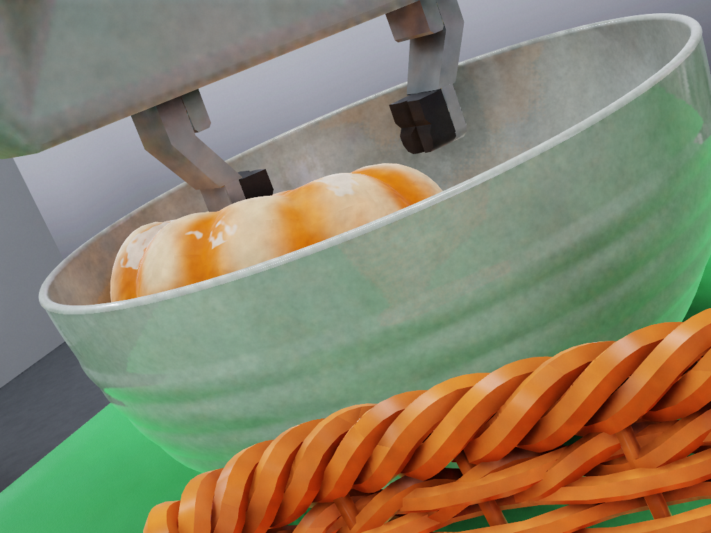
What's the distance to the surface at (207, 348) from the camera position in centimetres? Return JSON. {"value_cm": 26.6}
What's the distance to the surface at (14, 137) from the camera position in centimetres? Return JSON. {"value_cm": 29.9}
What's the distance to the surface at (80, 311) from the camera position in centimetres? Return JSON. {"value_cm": 28.5}
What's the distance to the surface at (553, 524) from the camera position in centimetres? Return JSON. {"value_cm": 16.0}
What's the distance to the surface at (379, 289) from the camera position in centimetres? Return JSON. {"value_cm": 25.2}
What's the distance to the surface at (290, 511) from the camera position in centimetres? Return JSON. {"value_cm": 17.1}
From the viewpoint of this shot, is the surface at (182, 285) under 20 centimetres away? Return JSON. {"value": false}
